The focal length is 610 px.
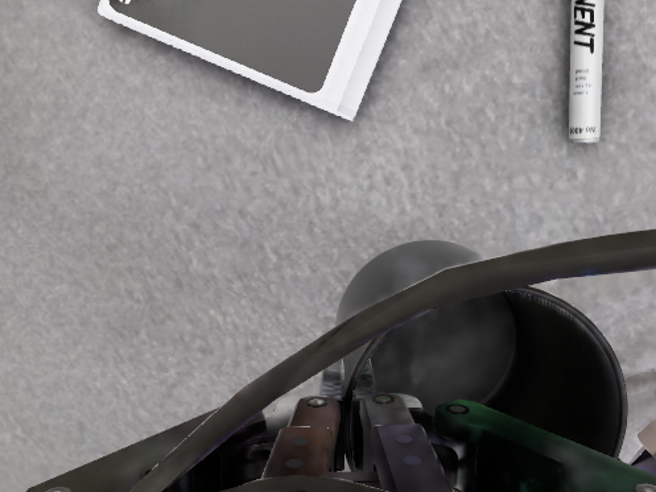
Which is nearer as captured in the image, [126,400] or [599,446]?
[599,446]

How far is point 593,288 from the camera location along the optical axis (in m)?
0.303

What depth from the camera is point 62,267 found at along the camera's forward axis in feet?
1.018

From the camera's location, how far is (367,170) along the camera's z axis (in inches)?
11.80

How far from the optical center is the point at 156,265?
0.310 m

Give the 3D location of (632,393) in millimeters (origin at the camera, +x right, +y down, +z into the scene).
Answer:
(156, 76, 306)

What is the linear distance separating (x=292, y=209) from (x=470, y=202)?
0.089m

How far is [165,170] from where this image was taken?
0.302 meters

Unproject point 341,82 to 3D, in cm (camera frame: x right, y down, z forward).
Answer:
(0.6, -7.4, 27.8)

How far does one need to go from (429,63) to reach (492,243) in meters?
0.093

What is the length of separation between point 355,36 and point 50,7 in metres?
0.142

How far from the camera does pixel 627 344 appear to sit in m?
0.311

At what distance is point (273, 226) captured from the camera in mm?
306

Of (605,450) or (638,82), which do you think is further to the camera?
(638,82)

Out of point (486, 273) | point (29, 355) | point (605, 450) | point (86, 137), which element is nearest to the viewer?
point (486, 273)

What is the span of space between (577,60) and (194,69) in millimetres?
177

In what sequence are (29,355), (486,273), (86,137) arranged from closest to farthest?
(486,273), (86,137), (29,355)

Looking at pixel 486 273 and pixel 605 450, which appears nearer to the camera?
pixel 486 273

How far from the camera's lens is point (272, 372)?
104mm

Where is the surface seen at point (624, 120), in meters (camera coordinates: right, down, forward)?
(0.143, -0.060, 0.294)

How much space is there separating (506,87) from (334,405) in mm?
198

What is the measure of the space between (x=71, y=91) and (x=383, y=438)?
9.56 inches

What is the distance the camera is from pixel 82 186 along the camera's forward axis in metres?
0.303
